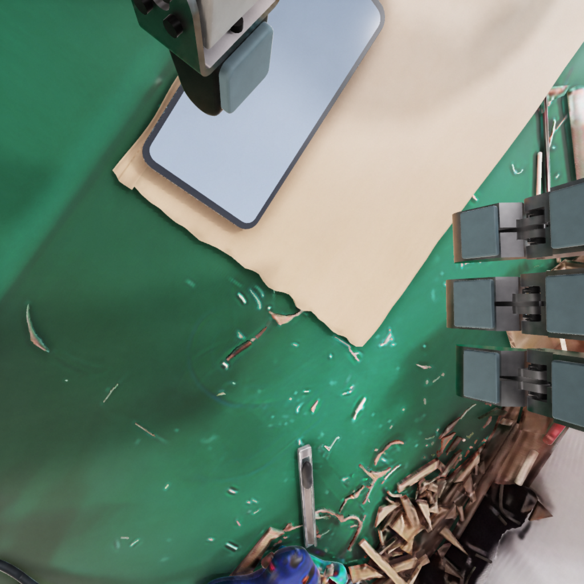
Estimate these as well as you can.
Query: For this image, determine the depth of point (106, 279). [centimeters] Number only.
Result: 19.8
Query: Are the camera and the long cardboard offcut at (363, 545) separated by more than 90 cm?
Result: nope
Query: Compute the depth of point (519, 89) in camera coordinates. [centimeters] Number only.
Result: 27.3
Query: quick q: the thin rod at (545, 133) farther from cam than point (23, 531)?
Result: yep
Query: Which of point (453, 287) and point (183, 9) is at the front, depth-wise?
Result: point (183, 9)
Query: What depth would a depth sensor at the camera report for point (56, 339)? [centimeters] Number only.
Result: 19.6
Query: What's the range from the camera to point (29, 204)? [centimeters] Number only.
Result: 17.3
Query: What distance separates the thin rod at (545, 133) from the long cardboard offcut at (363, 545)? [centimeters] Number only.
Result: 45.1
